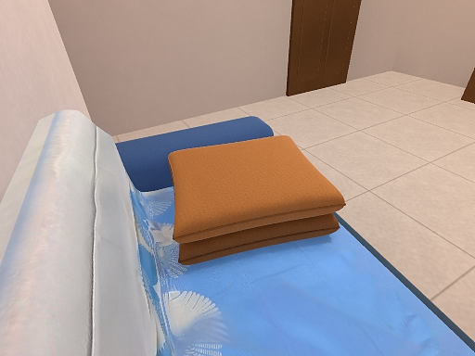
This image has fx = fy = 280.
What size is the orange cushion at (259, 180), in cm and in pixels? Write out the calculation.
Physical size ≈ 45.1 cm
Edges: (174, 198), (317, 169)
Size in the image = sqrt((317 - 174)^2 + (198 - 169)^2) = 146 px
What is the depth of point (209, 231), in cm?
75.4
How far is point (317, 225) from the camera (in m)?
0.851
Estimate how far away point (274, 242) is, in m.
0.855
